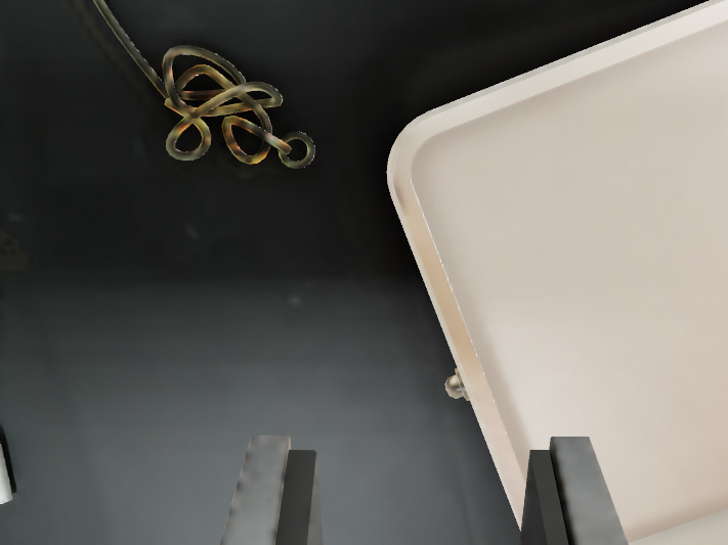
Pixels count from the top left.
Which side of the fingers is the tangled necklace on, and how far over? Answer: left by 4.5 cm
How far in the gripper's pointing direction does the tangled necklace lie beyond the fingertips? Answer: about 9.2 cm
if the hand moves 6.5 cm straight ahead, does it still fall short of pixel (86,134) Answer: yes
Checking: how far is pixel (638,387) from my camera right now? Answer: about 17.5 cm
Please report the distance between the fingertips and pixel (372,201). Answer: about 8.8 cm
